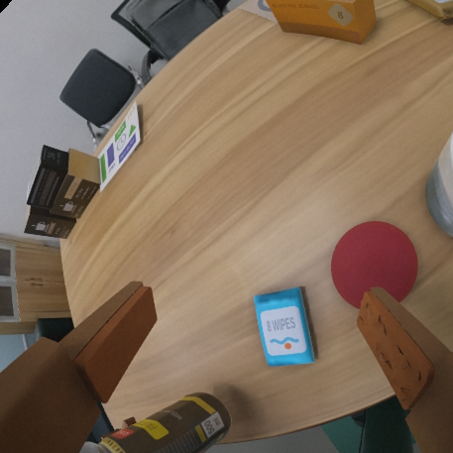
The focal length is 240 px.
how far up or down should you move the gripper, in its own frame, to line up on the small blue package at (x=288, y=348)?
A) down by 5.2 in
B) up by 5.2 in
A
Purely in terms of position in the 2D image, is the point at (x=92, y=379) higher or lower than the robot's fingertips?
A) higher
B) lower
B
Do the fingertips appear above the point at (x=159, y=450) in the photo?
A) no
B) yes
B
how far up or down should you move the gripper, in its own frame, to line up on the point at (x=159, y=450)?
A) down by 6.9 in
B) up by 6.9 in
A
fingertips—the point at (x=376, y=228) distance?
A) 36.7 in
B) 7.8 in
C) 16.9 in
B
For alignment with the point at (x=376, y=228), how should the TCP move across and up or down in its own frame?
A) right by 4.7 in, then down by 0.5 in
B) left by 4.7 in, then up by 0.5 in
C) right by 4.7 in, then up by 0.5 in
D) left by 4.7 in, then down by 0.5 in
A
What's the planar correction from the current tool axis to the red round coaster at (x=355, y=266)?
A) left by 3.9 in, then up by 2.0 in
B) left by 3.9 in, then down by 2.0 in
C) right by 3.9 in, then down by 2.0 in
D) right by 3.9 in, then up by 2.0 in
C
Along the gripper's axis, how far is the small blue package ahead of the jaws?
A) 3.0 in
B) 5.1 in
B
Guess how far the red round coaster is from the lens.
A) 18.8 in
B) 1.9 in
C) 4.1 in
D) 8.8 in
D
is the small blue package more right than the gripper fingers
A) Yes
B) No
A
